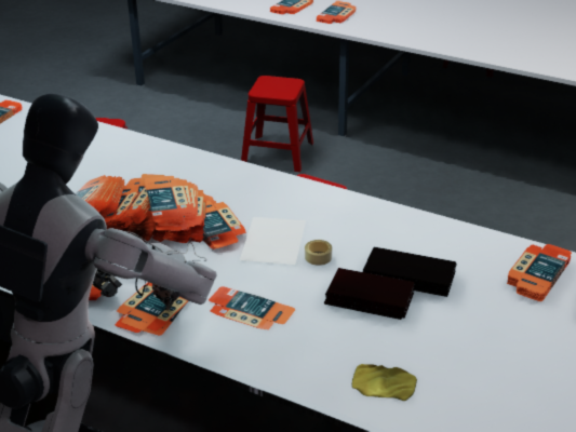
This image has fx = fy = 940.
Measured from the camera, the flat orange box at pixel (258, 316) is 10.6 ft away.
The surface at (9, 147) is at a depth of 14.0 ft.
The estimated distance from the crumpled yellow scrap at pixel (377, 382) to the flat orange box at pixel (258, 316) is 1.7 ft.
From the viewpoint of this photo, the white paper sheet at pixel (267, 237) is 12.0 ft away.
